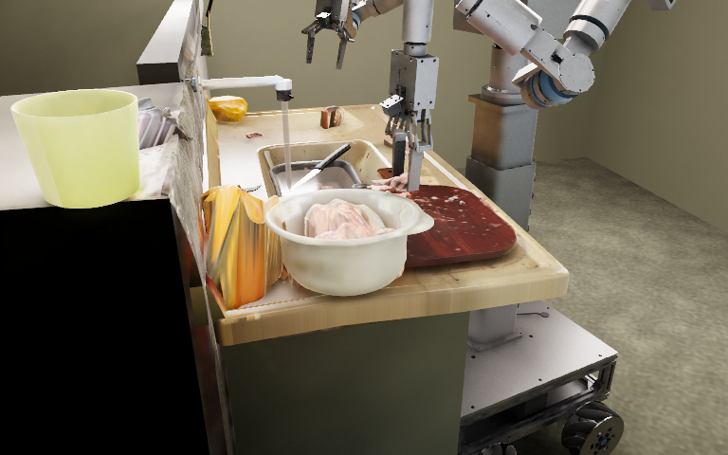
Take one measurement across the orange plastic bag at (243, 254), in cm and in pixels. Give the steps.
Real size ≈ 18.6 cm
Edges: (239, 187), (247, 303)
Size in the image = √((247 - 239)² + (303 - 187)²) = 116 px
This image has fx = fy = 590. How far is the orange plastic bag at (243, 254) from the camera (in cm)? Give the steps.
Distance from the camera = focal length × real size / size in the image = 590 × 18.6 / 116 = 94.6 cm
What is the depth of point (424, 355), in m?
1.148
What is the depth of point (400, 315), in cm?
94.8
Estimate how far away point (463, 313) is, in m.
1.127
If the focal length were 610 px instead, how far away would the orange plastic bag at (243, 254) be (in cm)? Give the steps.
Distance from the camera = focal length × real size / size in the image = 610 × 18.6 / 116 = 97.8 cm
